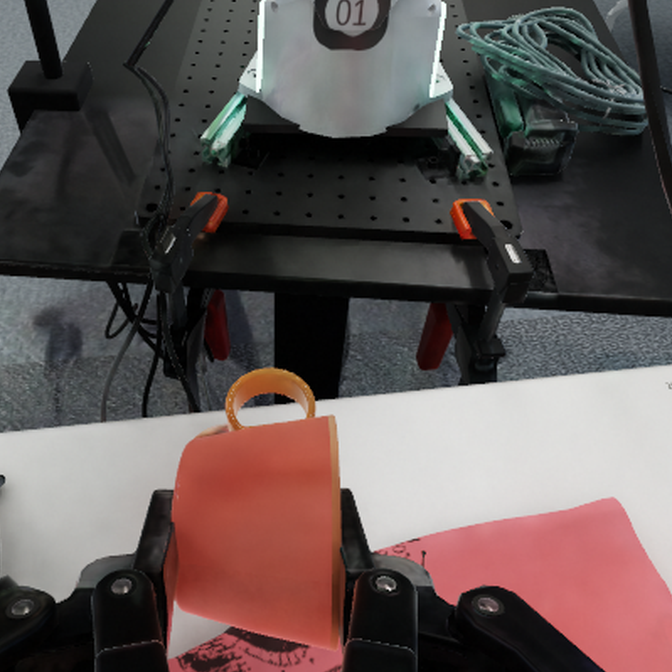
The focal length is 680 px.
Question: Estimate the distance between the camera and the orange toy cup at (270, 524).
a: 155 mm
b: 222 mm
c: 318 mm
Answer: a: 155 mm

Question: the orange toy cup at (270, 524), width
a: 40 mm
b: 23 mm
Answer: a: 40 mm

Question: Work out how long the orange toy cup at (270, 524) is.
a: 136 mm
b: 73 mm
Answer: b: 73 mm

